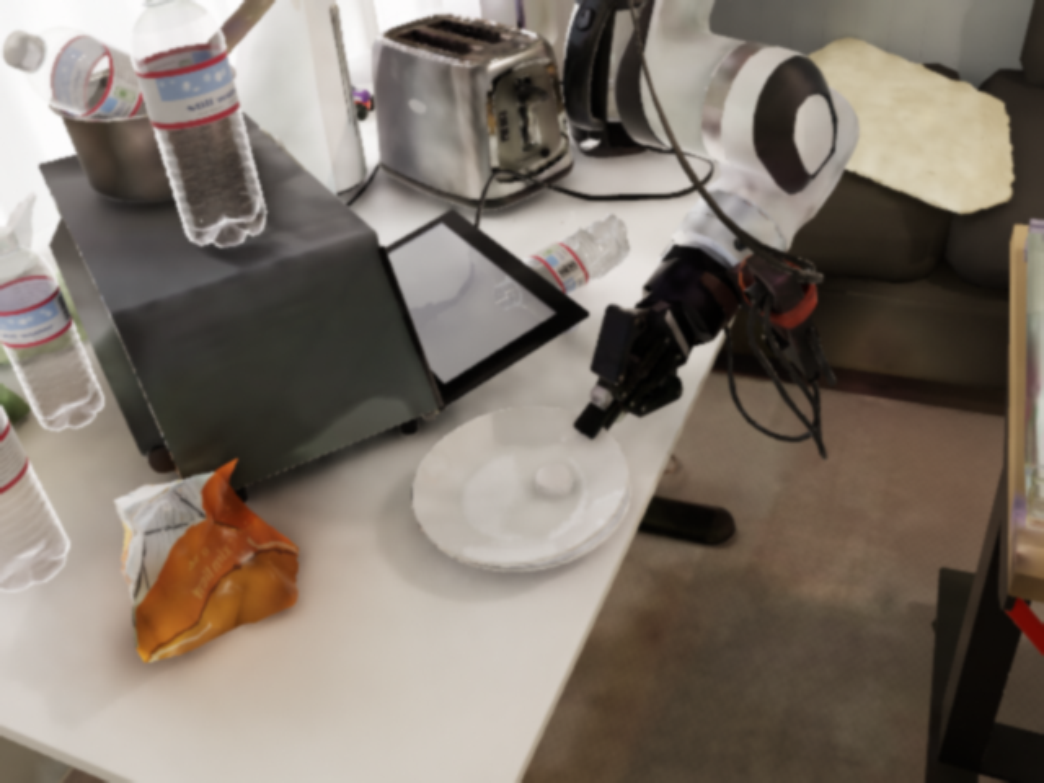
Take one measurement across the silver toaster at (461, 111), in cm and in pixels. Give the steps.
True size ≈ 25.1 cm
Edges: (376, 126), (562, 94)
Size in pixels = √((562 − 376)² + (126 − 94)²) = 189 px
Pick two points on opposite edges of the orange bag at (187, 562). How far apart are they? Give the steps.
True size ≈ 11.8 cm
Edges: (125, 580), (283, 535)
Size in pixels = √((283 − 125)² + (580 − 535)²) = 164 px
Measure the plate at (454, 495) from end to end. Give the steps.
True size ≈ 16.9 cm
Edges: (413, 486), (628, 486)
Size in pixels = 628 − 413 = 215 px
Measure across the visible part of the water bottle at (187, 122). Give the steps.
True size ≈ 6.1 cm
Edges: (155, 131), (239, 110)
Size in pixels = √((239 − 155)² + (131 − 110)²) = 87 px
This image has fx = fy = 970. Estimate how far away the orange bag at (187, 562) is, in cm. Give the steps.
Depth = focal length × true size / size in pixels = 970 × 11.8 / 164 = 69.8 cm
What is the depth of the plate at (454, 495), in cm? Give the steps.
Depth = focal length × true size / size in pixels = 970 × 16.9 / 215 = 76.2 cm
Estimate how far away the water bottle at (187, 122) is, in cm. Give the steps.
Depth = focal length × true size / size in pixels = 970 × 6.1 / 87 = 68.0 cm
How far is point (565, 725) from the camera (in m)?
1.47
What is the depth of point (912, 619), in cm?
157.6
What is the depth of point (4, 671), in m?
0.69
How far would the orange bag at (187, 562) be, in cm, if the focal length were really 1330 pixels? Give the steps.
Depth = focal length × true size / size in pixels = 1330 × 11.8 / 164 = 95.7 cm
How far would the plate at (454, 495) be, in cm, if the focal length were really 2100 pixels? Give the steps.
Depth = focal length × true size / size in pixels = 2100 × 16.9 / 215 = 165.1 cm
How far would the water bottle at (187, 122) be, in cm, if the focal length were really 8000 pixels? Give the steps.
Depth = focal length × true size / size in pixels = 8000 × 6.1 / 87 = 560.9 cm
